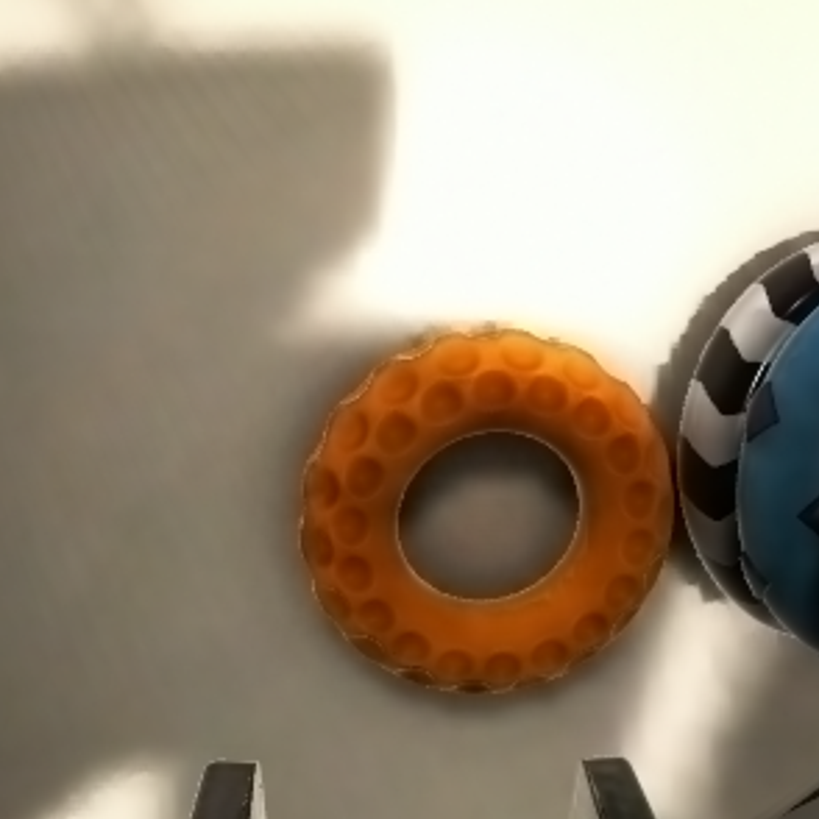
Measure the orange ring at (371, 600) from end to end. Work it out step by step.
Physical size ~ 8.5 cm
Edges: (304, 511), (673, 511)
Size in the image = 673 - 304 = 369 px
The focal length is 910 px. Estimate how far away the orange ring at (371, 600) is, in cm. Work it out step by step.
Depth = focal length * physical size / size in the image = 910 * 8.5 / 369 = 21.0 cm
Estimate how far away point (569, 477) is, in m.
0.218
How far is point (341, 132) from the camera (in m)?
0.193
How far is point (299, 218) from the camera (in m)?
0.198
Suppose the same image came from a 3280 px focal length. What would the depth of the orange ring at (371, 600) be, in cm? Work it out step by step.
Depth = focal length * physical size / size in the image = 3280 * 8.5 / 369 = 75.6 cm
